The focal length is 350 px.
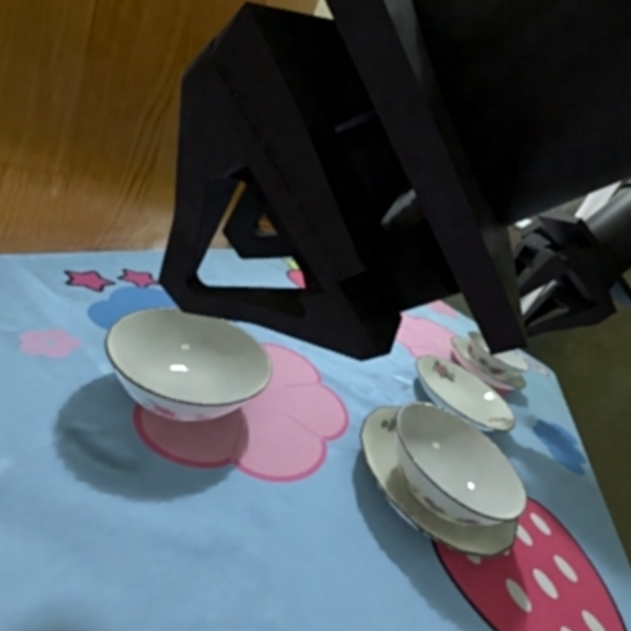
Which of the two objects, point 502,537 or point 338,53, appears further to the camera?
point 502,537

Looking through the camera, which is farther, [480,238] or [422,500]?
[422,500]

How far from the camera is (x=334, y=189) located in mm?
67

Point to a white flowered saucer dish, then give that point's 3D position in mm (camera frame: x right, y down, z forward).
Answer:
(444, 382), at (154, 80, 387)

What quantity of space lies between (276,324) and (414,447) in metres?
0.191

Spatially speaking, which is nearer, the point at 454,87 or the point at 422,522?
the point at 454,87

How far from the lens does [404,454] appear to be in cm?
19.8

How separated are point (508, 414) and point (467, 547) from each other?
0.681ft

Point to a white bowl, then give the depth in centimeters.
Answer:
(186, 361), 24.2 centimeters

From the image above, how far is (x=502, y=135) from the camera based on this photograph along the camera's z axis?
0.193ft

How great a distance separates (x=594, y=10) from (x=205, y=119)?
6.2cm

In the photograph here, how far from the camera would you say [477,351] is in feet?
1.457

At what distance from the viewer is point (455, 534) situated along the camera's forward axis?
20.1cm

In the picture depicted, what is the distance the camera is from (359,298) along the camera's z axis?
77mm

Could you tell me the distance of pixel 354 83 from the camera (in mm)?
77

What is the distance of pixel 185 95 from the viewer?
0.214 feet

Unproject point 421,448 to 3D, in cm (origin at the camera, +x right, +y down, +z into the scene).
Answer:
(8.1, 9.8, 24.5)

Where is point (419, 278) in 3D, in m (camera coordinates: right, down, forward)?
(0.025, -0.008, 0.077)

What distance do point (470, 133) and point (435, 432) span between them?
9.30 inches
